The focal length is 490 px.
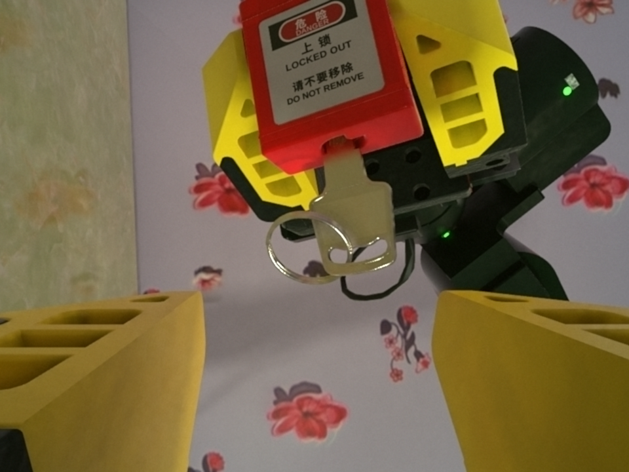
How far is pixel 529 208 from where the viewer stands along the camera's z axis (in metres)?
0.278

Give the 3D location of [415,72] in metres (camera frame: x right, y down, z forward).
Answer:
(0.027, -0.044, 0.134)

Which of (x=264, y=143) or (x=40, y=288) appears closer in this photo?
(x=264, y=143)

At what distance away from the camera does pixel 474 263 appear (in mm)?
268

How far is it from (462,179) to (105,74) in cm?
52.2

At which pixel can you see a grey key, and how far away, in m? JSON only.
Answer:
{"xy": [337, 217], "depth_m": 0.121}

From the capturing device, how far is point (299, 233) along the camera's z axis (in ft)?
0.663

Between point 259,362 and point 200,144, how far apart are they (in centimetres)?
34.3

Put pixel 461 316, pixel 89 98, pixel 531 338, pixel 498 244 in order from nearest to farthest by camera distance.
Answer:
pixel 531 338, pixel 461 316, pixel 498 244, pixel 89 98

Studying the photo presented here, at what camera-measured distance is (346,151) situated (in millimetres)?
124

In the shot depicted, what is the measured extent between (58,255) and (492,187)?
343 mm

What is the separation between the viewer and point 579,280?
81.2cm

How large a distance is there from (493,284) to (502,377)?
214mm

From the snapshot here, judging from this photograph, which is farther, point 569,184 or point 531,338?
point 569,184

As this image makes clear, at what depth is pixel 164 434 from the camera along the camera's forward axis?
6.5 centimetres

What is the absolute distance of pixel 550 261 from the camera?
808mm

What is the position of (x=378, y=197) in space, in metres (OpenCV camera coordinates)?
(0.015, -0.009, 0.119)

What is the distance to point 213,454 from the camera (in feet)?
2.367
